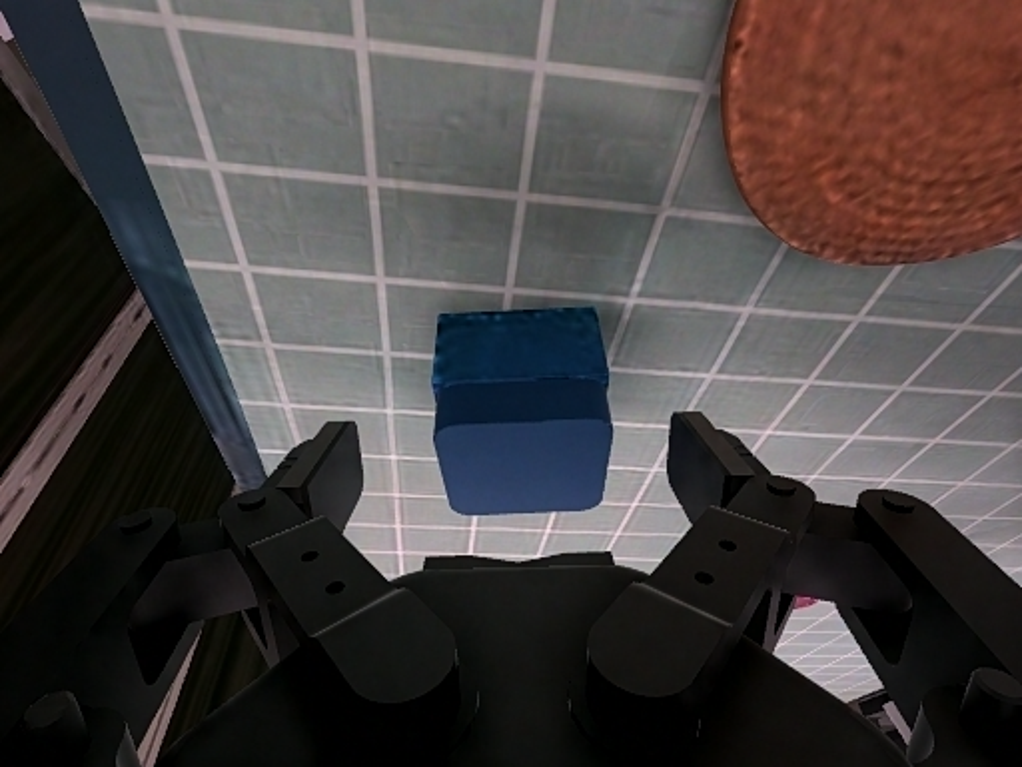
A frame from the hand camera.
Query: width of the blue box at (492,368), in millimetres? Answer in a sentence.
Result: I'd put it at 59 mm.
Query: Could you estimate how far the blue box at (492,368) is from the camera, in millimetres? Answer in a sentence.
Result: The camera is 191 mm from the blue box at (492,368).
